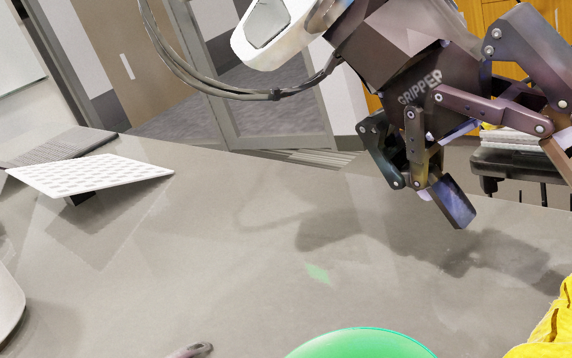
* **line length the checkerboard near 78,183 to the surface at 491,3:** 72.7 inches
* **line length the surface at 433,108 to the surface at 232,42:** 5.2 inches
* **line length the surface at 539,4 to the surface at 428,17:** 74.9 inches
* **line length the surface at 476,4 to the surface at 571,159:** 79.1 inches
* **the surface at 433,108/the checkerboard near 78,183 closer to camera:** the surface at 433,108
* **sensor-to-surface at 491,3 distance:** 76.9 inches
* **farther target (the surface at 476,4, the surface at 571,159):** the surface at 476,4
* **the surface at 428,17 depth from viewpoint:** 10.3 inches
